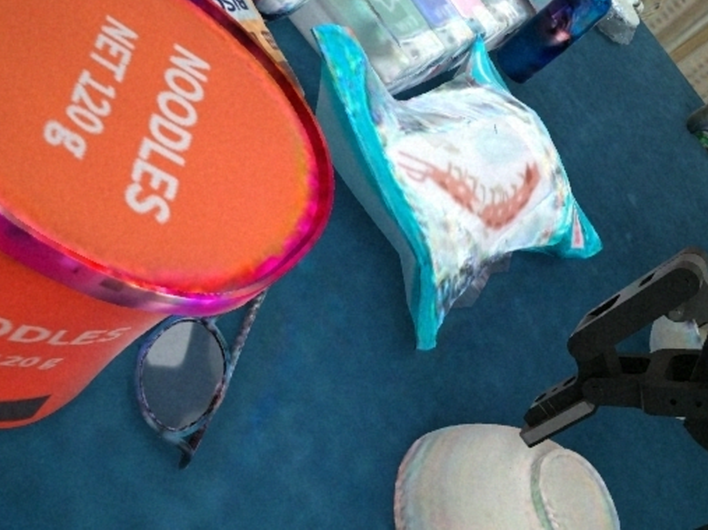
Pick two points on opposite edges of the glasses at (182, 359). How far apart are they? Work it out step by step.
Physical span ≈ 3.8 cm
Endpoints: (142, 343), (230, 379)
Span in pixels = √((230 - 142)² + (379 - 343)²) = 95 px
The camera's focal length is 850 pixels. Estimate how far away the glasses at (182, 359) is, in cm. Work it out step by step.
Depth = focal length × physical span / span in pixels = 850 × 3.8 / 95 = 34.0 cm
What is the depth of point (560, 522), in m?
0.359
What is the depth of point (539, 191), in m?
0.532
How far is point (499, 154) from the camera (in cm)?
50.3
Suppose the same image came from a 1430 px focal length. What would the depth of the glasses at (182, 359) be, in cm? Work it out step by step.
Depth = focal length × physical span / span in pixels = 1430 × 3.8 / 95 = 57.2 cm
